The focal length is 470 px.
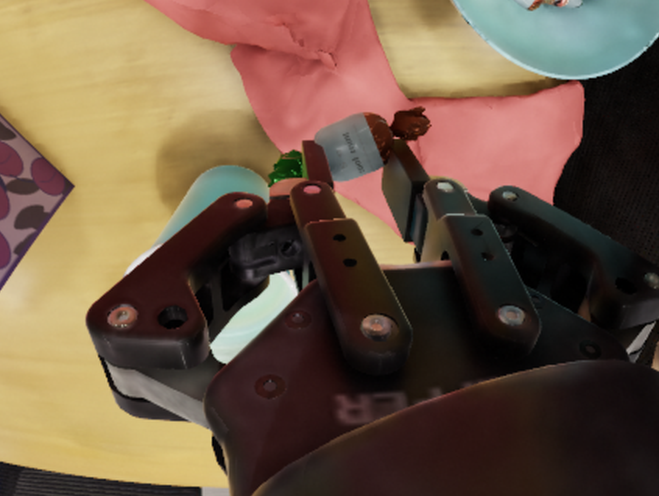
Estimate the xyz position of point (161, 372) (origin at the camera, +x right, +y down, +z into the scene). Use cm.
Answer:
(-3.1, 2.4, 8.2)

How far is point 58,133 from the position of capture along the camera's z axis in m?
0.281

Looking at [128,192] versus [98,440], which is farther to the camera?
[98,440]

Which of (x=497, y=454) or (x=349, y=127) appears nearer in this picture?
(x=497, y=454)

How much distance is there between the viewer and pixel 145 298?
0.281 feet

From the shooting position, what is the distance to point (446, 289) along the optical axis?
9.7 cm

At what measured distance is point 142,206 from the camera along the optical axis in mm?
322

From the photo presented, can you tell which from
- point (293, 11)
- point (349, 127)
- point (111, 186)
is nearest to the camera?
point (349, 127)

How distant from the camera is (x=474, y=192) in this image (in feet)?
1.075

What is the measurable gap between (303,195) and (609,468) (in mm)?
99

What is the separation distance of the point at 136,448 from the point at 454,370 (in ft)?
1.860

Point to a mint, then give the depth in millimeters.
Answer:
[349,144], 156 millimeters

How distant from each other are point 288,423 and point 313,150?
104 mm

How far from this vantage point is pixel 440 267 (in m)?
0.103

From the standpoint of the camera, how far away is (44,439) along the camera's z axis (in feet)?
1.695

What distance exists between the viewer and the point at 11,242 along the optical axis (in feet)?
0.756

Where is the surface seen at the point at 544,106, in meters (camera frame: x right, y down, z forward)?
(0.145, -0.089, 0.279)
